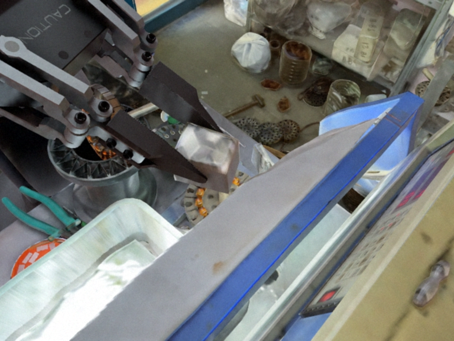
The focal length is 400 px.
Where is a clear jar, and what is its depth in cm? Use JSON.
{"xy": [295, 71], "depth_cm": 193.2}
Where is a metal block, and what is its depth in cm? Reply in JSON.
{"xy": [194, 140], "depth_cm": 22.9}
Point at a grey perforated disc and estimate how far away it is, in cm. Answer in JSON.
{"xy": [275, 132], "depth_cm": 180.8}
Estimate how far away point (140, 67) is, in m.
0.222
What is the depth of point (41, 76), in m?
0.185
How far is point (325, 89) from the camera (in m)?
1.979
